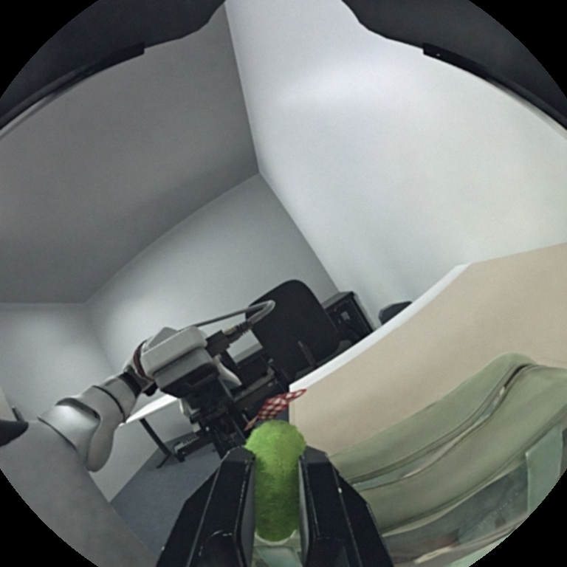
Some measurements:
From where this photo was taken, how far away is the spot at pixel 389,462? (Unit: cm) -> Depth: 9.9 cm.
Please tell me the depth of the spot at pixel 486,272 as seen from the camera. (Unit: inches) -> Depth: 19.7 in.
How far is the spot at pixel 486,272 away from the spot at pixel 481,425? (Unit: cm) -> I get 65.5 cm.
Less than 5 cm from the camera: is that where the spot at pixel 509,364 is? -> no
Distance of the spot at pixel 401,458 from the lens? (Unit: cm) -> Somewhere near 9.6 cm.
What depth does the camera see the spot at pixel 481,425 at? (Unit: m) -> Close to 0.075 m.
